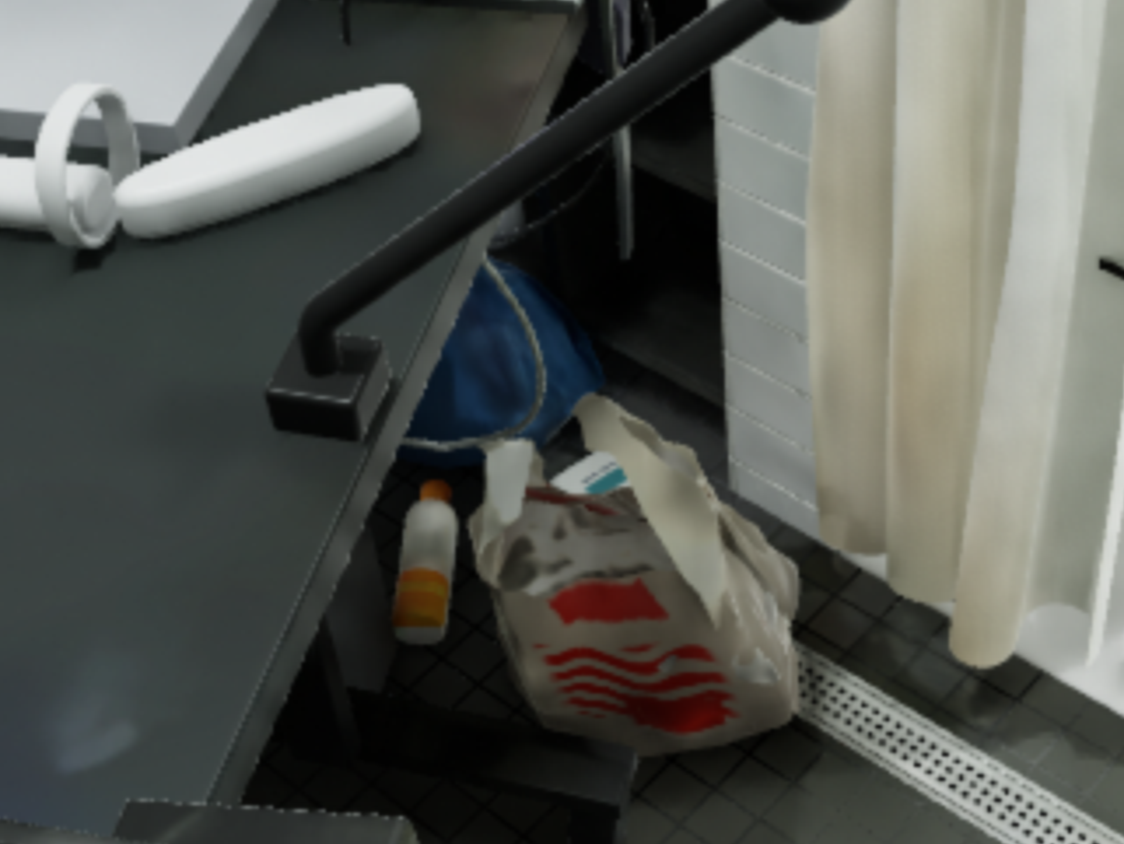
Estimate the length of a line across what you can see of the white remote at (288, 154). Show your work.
Physical span ≈ 18.2 cm
Opposite edges: (119, 214), (416, 109)
Span in pixels = sqrt((416 - 119)^2 + (214 - 109)^2) = 315 px
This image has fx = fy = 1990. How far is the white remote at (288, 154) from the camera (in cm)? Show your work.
Distance = focal length * physical span / span in pixels = 1990 * 18.2 / 315 = 115.0 cm
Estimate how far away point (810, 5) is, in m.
0.787
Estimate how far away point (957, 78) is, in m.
1.462
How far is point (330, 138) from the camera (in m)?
1.131
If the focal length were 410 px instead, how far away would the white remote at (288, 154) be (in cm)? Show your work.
Distance = focal length * physical span / span in pixels = 410 * 18.2 / 315 = 23.7 cm
